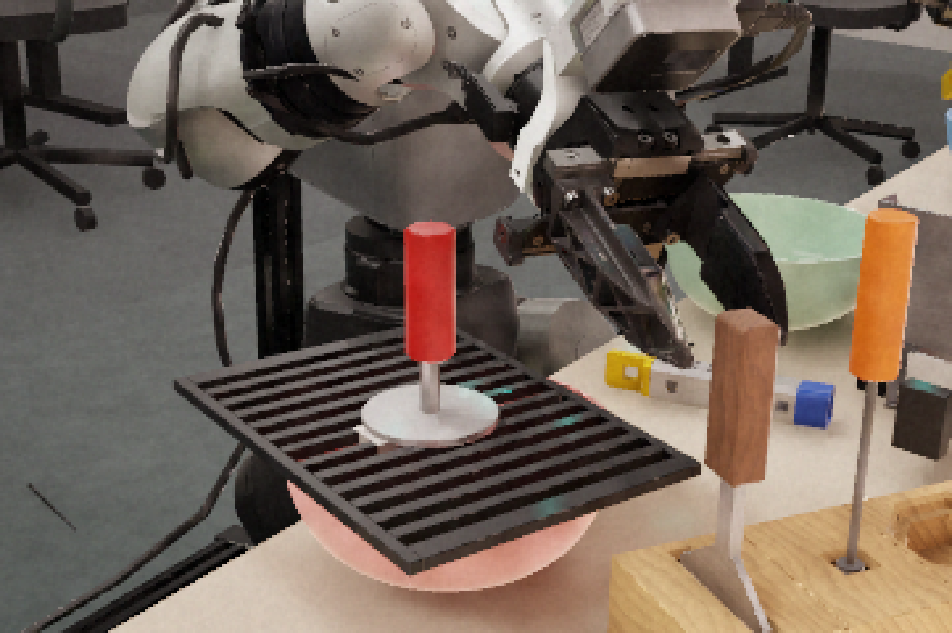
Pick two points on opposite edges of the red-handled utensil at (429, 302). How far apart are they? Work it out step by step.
Actual span ≈ 8.2 cm
Edge pixels: (429, 222), (429, 448)
Span in pixels = 448 - 222 = 226 px
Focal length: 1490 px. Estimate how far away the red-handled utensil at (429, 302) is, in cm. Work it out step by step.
Distance from the camera = focal length * actual span / span in pixels = 1490 * 8.2 / 226 = 54.1 cm
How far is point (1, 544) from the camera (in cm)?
207.8
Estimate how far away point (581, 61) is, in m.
0.501
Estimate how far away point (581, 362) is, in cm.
78.7
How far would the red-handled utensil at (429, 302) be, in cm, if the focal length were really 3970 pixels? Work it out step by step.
Distance from the camera = focal length * actual span / span in pixels = 3970 * 8.2 / 226 = 144.0 cm
